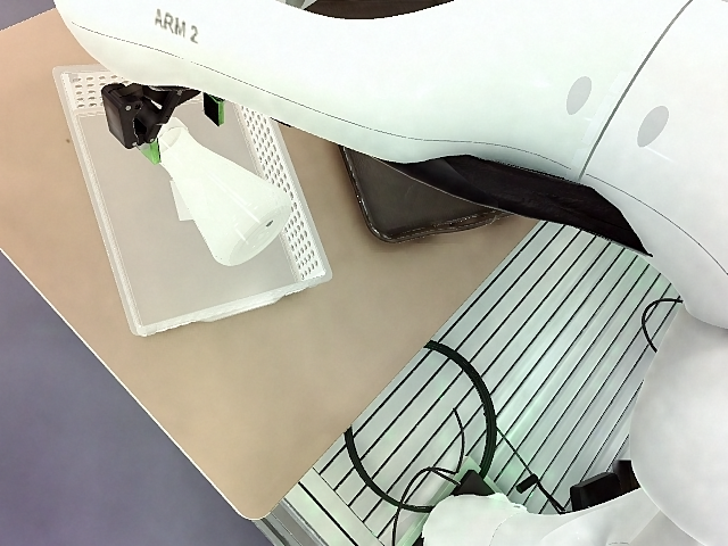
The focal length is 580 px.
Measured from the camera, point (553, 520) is 62 centimeters away.
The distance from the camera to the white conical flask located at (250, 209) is 58 centimeters.
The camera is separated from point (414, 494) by 83 centimeters.
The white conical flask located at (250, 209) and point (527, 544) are 46 centimeters apart.
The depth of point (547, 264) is 104 centimeters.
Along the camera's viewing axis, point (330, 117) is 27 centimeters out.
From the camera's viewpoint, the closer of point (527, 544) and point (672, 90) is point (672, 90).
